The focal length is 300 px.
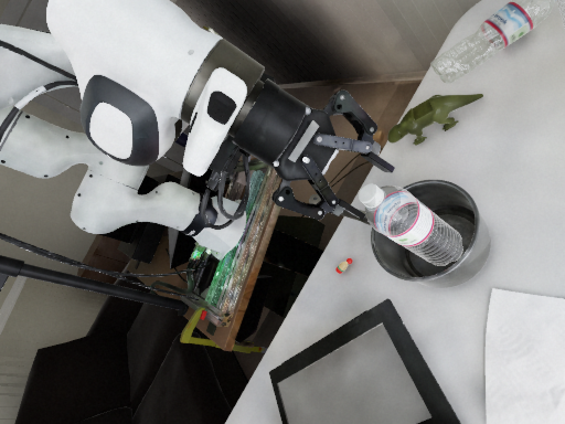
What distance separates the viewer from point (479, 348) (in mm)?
385

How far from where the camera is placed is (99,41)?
24.6cm

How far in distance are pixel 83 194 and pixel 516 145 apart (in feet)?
2.629

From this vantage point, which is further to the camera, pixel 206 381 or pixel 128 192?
pixel 206 381

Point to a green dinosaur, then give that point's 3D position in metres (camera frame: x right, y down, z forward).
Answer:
(439, 109), at (0.271, -0.176, 0.517)

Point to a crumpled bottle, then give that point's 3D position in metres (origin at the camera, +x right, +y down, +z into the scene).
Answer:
(493,32), at (0.353, -0.300, 0.501)

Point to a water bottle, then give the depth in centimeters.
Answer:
[429,245], 39.4 centimeters

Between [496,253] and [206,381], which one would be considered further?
[206,381]

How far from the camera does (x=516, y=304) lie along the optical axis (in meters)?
0.372

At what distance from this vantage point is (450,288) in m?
0.438

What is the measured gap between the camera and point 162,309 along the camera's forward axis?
200.0 cm

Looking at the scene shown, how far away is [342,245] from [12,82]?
569mm

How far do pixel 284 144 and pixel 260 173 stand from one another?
25.97 inches

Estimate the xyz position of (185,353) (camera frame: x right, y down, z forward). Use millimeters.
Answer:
(-499, 732, 1547)

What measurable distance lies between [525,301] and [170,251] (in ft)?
3.054

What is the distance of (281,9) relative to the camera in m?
1.845

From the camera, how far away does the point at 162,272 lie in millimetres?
1297

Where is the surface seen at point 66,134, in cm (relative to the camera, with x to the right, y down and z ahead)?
(-43.3, -15.6, 60.1)

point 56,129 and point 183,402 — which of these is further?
point 183,402

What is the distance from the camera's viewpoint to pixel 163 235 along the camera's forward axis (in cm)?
144.8
